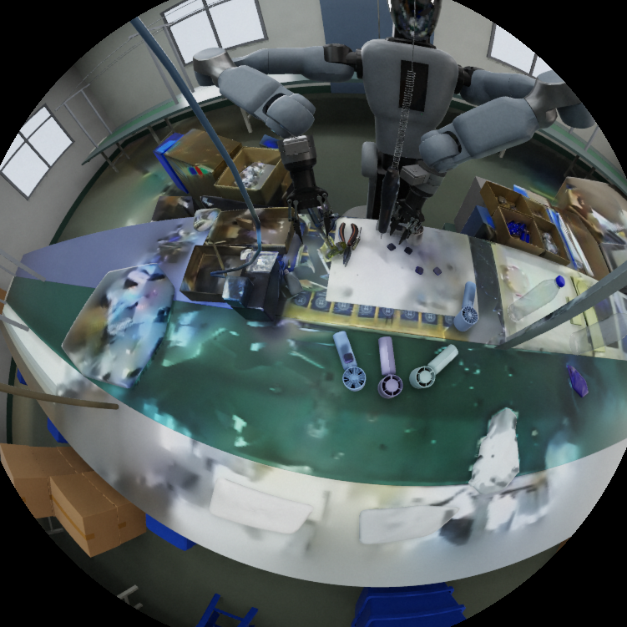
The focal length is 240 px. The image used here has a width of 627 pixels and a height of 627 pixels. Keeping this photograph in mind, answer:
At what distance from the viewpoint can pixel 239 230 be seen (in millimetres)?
789

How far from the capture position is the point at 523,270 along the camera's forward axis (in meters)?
0.610

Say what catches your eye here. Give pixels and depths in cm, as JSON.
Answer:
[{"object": "white sheet", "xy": [266, 515], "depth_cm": 46.2}, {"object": "white mat", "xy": [393, 281], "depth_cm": 65.5}, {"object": "large white cloth", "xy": [488, 476], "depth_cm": 40.3}, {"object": "handheld fan", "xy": [356, 379], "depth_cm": 52.3}]

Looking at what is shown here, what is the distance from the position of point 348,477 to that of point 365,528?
0.529 feet

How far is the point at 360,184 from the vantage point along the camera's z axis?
1802 millimetres

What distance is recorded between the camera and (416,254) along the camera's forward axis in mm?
677

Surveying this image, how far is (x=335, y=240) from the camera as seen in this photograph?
28.57 inches

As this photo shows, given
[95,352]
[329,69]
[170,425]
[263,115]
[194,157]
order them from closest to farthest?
[263,115] < [329,69] < [170,425] < [95,352] < [194,157]

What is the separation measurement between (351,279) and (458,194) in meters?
1.861

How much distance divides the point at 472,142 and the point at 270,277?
1.882 ft

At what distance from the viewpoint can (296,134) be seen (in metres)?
0.375

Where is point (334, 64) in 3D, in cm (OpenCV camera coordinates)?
(5.8, -65.4, 37.3)

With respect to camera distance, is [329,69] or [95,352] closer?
[329,69]

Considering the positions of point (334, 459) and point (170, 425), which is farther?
point (170, 425)

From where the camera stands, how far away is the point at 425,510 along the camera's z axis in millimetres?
414

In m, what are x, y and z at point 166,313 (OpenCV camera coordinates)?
(-0.500, 0.000, 0.700)

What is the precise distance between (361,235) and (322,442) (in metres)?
0.614

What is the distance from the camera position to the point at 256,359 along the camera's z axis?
24.69 inches
